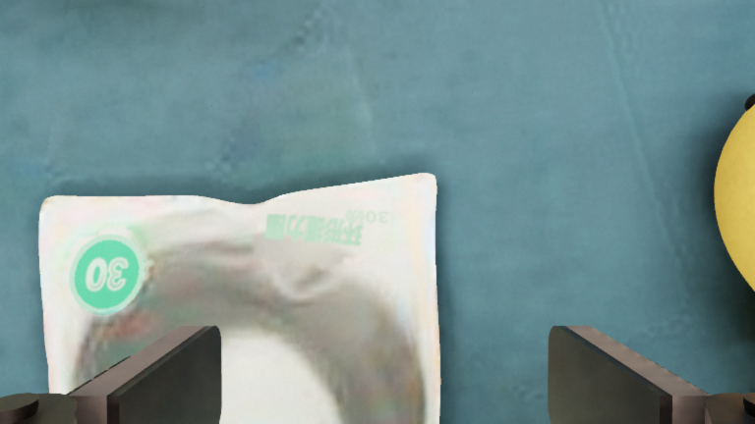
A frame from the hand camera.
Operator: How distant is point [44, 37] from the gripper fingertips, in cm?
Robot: approx. 21.6 cm
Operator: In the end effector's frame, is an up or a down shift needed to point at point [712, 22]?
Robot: up
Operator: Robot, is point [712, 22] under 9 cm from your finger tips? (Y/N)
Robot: N
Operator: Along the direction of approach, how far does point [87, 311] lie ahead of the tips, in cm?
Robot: approx. 9.6 cm
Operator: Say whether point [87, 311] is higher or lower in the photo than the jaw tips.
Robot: higher
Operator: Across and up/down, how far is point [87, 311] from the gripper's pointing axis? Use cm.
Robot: 12.2 cm to the left, 1.0 cm down
